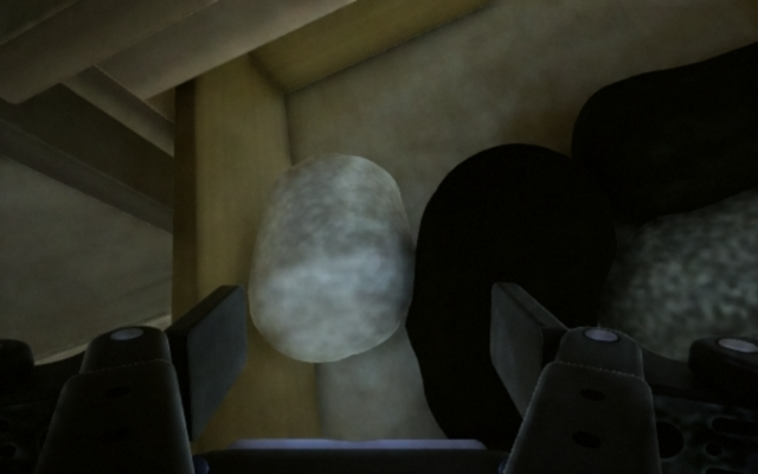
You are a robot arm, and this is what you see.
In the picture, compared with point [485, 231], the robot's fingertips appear lower.
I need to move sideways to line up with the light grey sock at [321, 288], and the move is 18 millimeters to the left.
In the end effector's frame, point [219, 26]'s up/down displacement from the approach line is 93 millimeters up.
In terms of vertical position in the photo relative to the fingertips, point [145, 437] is further down.
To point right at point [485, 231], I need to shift 37 millimeters to the right and 20 millimeters up.
